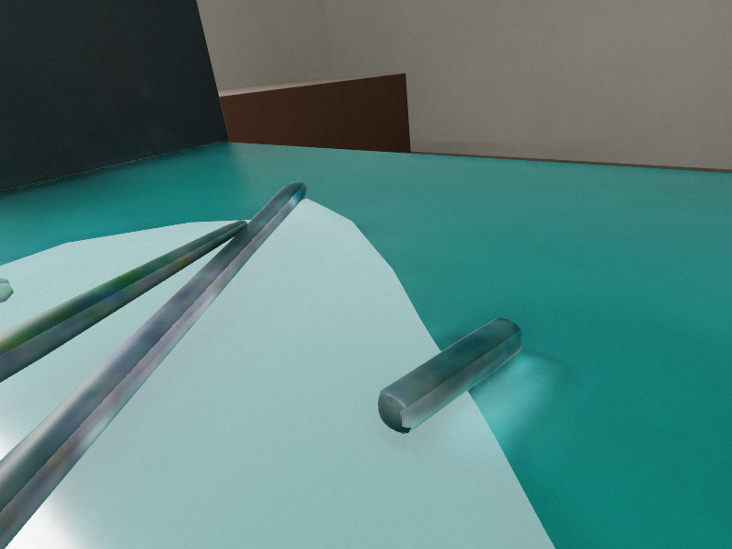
### Please determine whether the surface at (x=565, y=192) is closer to the camera than the long thin grey rod at (x=38, y=457). Yes or no?
no

### is the surface at (x=570, y=265) further away than 6 cm from cam
Yes or no?
yes

### Are the camera and the surface at (x=211, y=187) separated by more than 49 cm? Yes or no?
no

### What's the range from the camera to the surface at (x=625, y=257) in cm? Leave out the unit.
13.8

